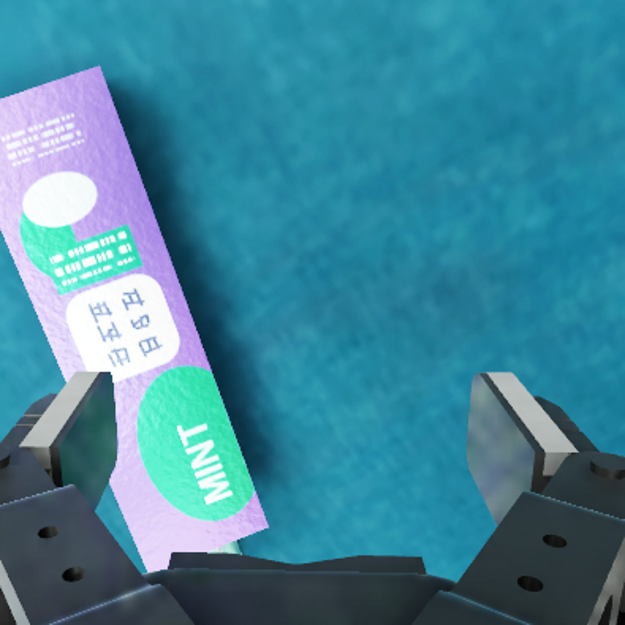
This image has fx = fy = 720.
Q1. From the camera, how far is the surface at x=374, y=318?
(A) 0.632 m
(B) 0.212 m
(C) 0.439 m
(D) 0.305 m
A1. (D)

Q2. Depth estimate for the surface at x=215, y=605, please.
(A) 0.078 m
(B) 0.037 m
A2. (A)

Q3. Depth of the surface at x=445, y=285 from the viewer?
(A) 0.083 m
(B) 0.303 m
(C) 0.158 m
A3. (B)

Q4. If I'm looking through this camera, how far away is the surface at x=454, y=212?
(A) 0.295 m
(B) 0.161 m
A4. (A)

Q5. What's the depth to the surface at x=467, y=491?
(A) 0.331 m
(B) 0.478 m
A5. (A)

Q6. Where along the depth axis is the surface at x=86, y=40, counting from the camera?
(A) 1.133 m
(B) 0.268 m
(C) 0.700 m
(D) 0.433 m
A6. (B)

Q7. Report the depth value at the surface at x=393, y=176.
(A) 0.426 m
(B) 0.289 m
A7. (B)

Q8. Q: distance between the surface at x=215, y=605 and the surface at x=445, y=285?
(A) 0.382 m
(B) 0.238 m
A8. (B)

